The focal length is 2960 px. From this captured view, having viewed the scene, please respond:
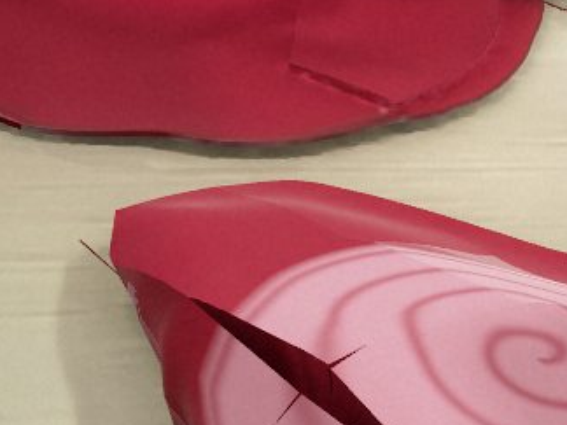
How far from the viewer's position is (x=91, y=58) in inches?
25.96

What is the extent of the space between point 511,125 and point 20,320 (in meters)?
0.137

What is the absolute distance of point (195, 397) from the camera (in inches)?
21.40

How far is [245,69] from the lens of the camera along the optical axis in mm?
660

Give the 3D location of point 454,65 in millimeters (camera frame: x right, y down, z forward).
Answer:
(39, -34, 675)

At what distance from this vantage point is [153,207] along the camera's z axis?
0.604 meters

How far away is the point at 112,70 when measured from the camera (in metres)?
0.657

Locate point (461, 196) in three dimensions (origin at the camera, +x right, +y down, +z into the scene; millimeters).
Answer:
(39, -3, 647)

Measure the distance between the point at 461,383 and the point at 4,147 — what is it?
156mm

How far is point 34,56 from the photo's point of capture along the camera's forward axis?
66.0 centimetres

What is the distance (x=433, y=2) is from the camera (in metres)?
0.682

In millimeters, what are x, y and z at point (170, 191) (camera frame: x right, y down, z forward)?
(-24, -5, 638)

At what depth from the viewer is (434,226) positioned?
62.9cm

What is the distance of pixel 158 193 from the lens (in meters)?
0.637
